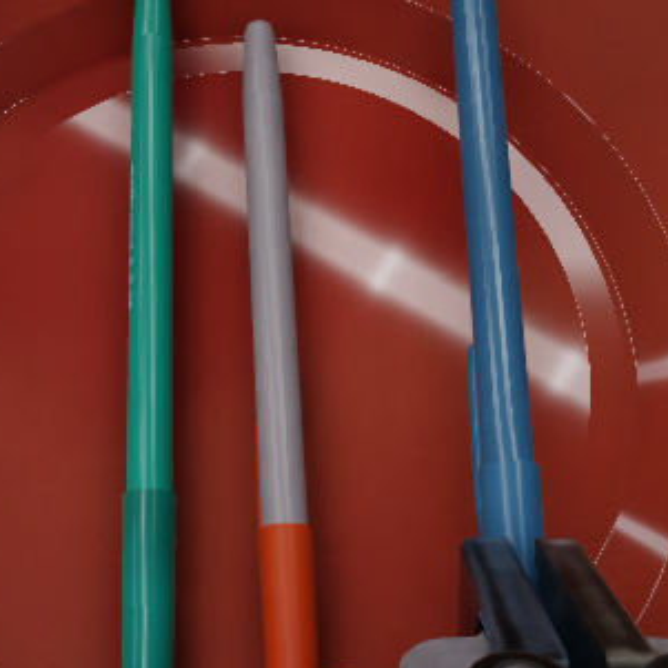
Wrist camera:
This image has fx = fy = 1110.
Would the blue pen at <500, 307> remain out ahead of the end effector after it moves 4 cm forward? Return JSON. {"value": false}
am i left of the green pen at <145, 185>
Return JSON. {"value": false}
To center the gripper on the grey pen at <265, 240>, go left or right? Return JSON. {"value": "left"}
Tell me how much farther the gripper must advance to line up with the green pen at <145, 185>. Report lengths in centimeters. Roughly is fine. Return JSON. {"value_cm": 7}
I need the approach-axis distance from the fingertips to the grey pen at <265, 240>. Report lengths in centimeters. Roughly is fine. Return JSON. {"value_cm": 6}
